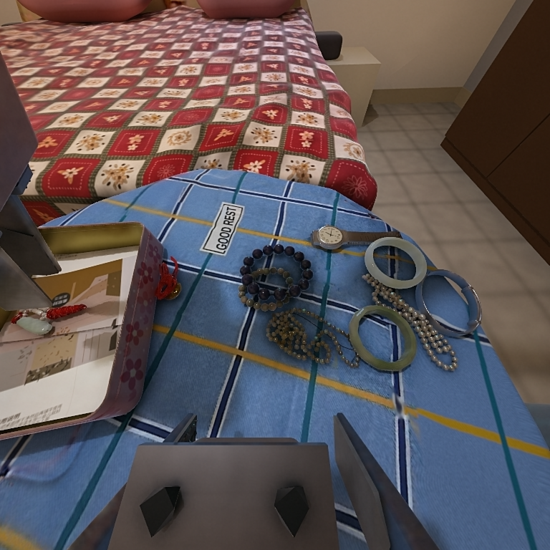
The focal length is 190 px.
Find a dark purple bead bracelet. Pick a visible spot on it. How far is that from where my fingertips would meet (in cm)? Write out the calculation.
Where the fingertips would meet: at (265, 435), depth ≈ 11.6 cm
Dark purple bead bracelet: at (303, 286), depth ≈ 22.2 cm
Ahead = object depth - fingertip depth = 22.2 - 11.6 = 10.6 cm
Right of the fingertips ≈ 3.9 cm
Down from the fingertips ≈ -8.5 cm
Distance = √(ahead² + right² + down²) = √(10.6² + 3.9² + (-8.5)²) = 14.1 cm
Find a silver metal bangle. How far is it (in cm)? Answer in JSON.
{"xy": [475, 322], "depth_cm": 20.1}
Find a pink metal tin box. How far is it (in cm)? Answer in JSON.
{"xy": [134, 364], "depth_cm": 17.8}
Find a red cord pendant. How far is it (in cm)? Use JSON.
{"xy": [172, 283], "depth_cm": 23.6}
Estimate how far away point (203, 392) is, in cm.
18.2
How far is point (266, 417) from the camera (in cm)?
17.2
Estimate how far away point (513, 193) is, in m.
1.067
